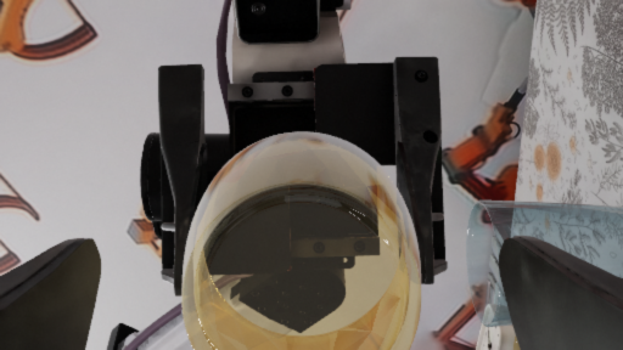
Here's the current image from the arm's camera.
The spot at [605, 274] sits 12 cm from the camera.
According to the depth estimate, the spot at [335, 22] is 35 cm from the camera.
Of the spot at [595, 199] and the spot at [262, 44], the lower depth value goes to the spot at [262, 44].
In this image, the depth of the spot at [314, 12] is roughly 32 cm.
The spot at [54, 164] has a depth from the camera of 86 cm.
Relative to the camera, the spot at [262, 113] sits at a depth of 34 cm.
